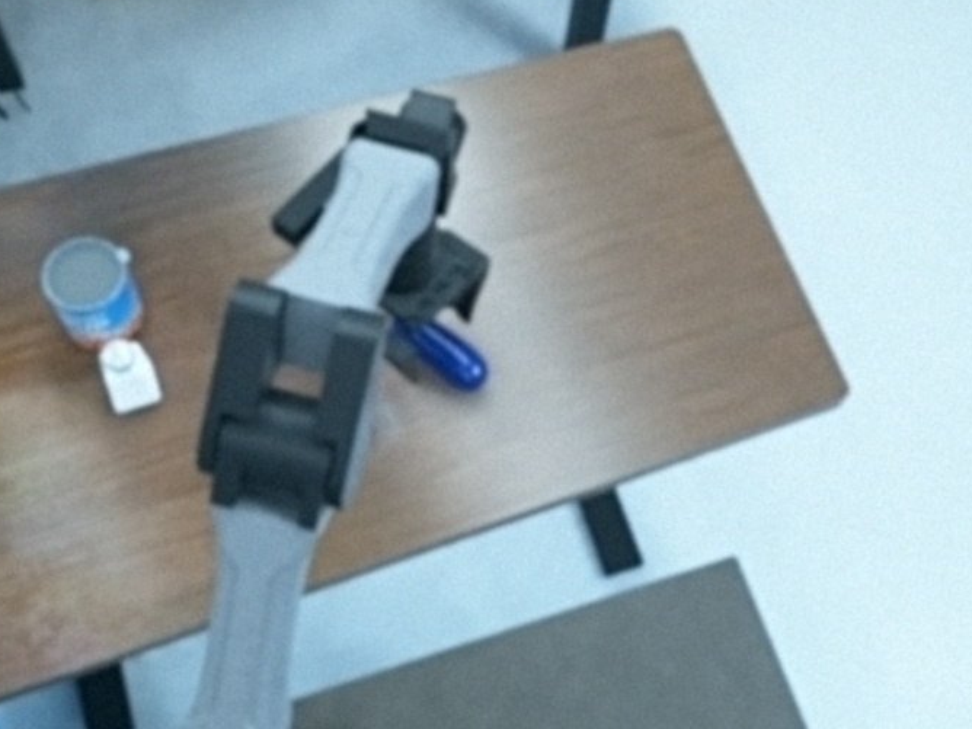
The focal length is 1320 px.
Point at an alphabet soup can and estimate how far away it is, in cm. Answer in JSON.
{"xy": [127, 309], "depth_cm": 114.2}
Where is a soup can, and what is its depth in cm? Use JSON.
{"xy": [86, 288], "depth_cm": 111.1}
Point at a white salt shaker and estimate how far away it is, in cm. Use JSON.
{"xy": [122, 367], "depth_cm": 109.2}
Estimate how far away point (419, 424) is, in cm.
116.8
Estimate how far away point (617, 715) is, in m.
1.057
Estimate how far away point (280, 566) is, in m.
0.795
